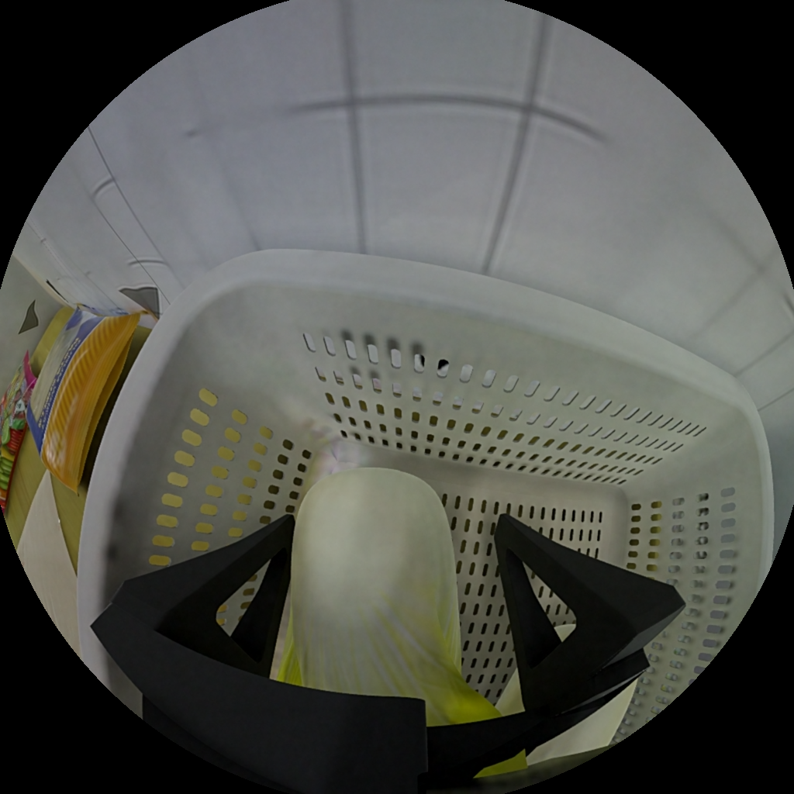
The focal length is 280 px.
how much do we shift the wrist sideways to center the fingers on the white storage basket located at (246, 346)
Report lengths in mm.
left by 53 mm
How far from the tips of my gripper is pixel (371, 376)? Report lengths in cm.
6.2 cm
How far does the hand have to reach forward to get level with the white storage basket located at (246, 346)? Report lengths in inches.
0.3 in
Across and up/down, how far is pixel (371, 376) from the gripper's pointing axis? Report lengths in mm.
left by 8 mm, up by 60 mm
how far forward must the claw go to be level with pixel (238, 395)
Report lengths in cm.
0.7 cm
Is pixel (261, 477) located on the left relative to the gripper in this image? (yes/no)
yes
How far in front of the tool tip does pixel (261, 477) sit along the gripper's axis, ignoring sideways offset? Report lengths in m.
0.010 m
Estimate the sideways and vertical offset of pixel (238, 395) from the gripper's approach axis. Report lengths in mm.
left by 60 mm, up by 55 mm
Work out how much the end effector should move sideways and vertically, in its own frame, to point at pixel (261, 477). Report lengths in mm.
left by 59 mm, up by 16 mm
